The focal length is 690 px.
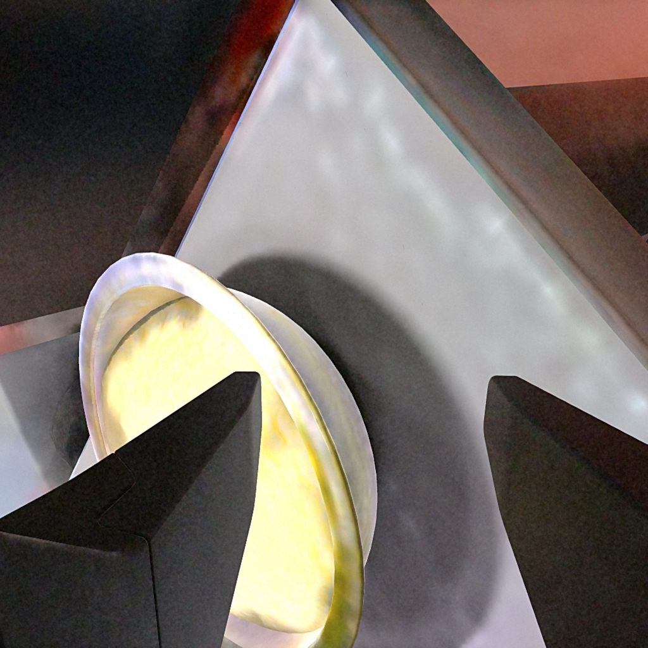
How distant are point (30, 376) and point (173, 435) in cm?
188.4

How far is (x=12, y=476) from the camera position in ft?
5.430

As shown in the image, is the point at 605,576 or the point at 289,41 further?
the point at 289,41

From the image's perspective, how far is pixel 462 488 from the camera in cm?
23.6

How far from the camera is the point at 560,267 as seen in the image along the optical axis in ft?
0.619

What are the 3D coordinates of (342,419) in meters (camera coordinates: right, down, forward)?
(0.006, 0.032, 0.230)

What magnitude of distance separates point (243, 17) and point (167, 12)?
0.290m

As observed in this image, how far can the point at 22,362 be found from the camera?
181.5 centimetres

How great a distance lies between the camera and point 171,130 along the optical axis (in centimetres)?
139.6

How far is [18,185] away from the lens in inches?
51.26

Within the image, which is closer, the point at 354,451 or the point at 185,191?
the point at 354,451

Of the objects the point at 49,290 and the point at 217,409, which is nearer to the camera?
the point at 217,409

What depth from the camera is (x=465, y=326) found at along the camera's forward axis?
217 mm

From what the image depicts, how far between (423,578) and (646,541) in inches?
8.43

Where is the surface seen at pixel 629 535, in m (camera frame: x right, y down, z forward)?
(0.029, 0.020, 0.067)

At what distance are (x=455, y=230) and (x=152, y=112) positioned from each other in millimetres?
1224

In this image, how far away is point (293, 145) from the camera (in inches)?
9.78

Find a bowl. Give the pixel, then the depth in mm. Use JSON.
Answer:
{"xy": [128, 293], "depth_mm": 273}
